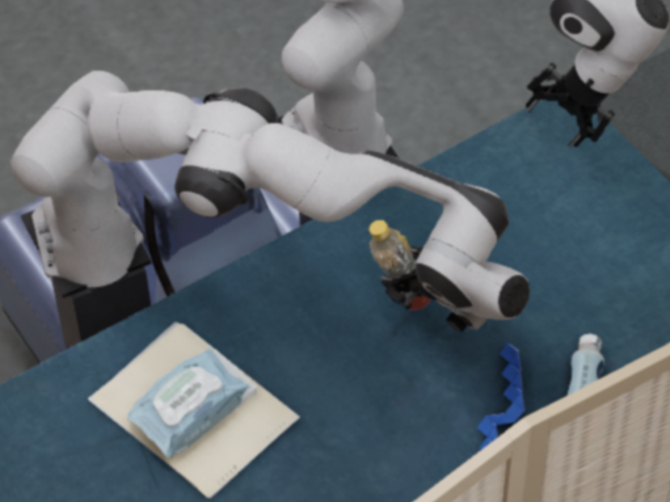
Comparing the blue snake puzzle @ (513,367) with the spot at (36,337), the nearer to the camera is the blue snake puzzle @ (513,367).
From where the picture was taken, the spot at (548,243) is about 3.87m away.
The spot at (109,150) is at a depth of 3.47m.
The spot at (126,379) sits 3.70m from the camera.
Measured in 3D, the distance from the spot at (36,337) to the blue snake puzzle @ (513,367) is 1.15m.
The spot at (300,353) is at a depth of 3.73m.
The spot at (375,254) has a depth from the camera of 3.61m.
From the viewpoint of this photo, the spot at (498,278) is 3.38m away.
